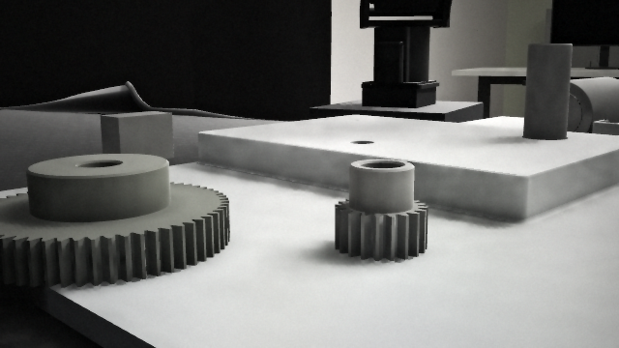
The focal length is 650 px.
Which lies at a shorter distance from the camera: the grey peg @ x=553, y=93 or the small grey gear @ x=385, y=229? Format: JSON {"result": "small grey gear"}
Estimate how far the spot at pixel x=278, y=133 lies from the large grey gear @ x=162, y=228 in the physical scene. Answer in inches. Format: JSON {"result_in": 5.4}
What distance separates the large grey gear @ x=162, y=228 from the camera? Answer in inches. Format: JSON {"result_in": 5.5}
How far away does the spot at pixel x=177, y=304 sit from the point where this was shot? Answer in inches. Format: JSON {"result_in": 4.9}
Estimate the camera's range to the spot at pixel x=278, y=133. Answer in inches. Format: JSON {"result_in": 10.7}
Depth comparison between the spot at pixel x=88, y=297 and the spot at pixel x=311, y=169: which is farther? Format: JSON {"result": "spot at pixel x=311, y=169"}
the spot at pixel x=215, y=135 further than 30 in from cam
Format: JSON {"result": false}
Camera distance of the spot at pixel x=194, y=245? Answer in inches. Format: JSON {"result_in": 5.8}
